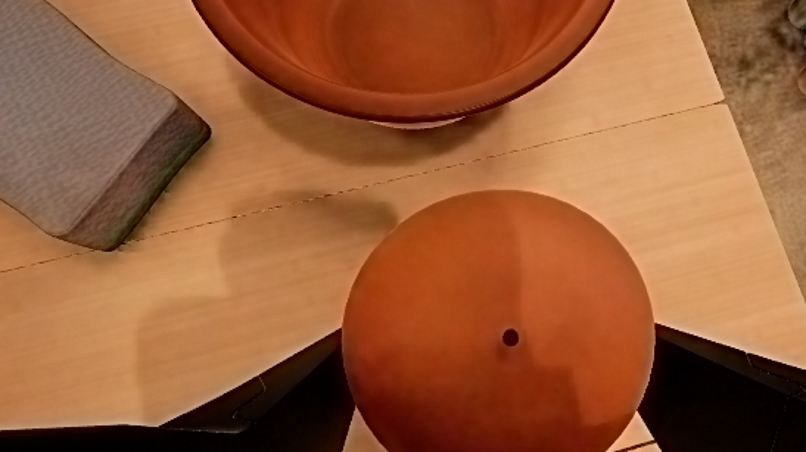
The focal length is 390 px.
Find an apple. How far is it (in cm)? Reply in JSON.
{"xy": [522, 326], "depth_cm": 7.1}
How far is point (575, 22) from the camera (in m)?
0.13
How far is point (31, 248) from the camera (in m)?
0.18
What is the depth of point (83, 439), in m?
0.03
